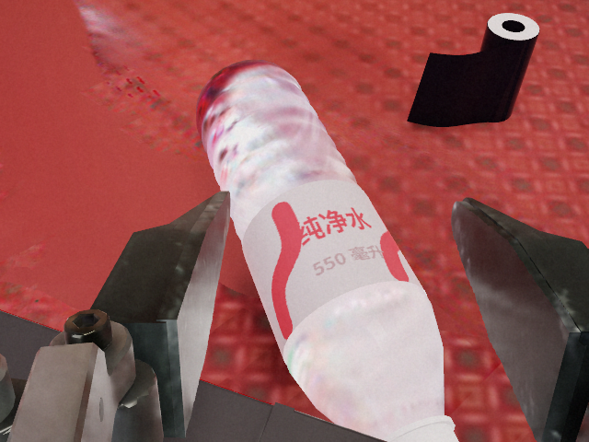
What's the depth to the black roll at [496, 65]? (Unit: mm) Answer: 338
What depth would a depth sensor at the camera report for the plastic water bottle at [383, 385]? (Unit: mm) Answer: 203
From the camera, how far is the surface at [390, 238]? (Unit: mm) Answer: 245
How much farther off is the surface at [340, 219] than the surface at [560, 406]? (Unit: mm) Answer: 155
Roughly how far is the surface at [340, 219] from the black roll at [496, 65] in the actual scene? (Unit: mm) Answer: 164
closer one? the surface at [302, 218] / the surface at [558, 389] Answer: surface at [558, 389]
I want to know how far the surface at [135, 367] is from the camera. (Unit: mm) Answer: 75
